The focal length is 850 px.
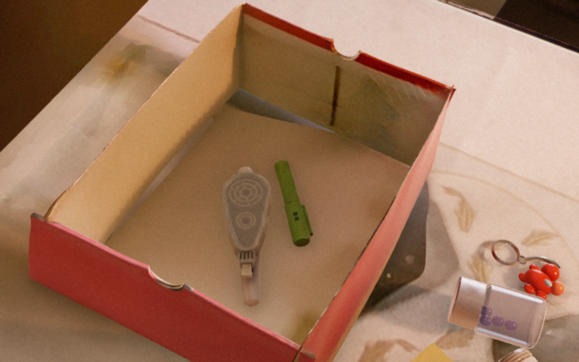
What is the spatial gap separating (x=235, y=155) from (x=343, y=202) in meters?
0.11

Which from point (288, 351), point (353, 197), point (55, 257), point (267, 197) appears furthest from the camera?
point (353, 197)

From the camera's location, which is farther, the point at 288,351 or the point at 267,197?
the point at 267,197

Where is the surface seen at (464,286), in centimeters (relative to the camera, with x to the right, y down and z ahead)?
(13.4, 8.1, 65.8)

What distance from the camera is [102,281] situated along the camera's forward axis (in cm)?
62.2

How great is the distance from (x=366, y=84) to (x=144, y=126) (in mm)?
192

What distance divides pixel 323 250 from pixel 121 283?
0.18m

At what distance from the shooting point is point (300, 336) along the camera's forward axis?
0.67 meters

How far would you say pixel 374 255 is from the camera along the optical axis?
0.64m

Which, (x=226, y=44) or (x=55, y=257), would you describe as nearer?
(x=55, y=257)

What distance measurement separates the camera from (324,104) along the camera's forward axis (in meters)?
0.78

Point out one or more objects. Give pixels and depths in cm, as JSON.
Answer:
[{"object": "green marker pen", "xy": [286, 185], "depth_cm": 73.7}, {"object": "translucent jar", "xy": [504, 315], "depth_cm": 64.6}, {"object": "grey correction tape", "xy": [246, 240], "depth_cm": 67.8}, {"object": "red figure keychain", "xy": [546, 283], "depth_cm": 69.1}]

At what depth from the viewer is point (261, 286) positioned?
2.272 ft

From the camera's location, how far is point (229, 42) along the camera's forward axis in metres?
0.76

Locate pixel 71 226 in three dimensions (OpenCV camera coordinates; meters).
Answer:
(-0.163, 0.034, 0.636)

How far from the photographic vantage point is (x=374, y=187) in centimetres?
75.9

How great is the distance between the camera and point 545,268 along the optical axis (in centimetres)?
70.3

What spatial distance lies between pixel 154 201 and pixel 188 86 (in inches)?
4.07
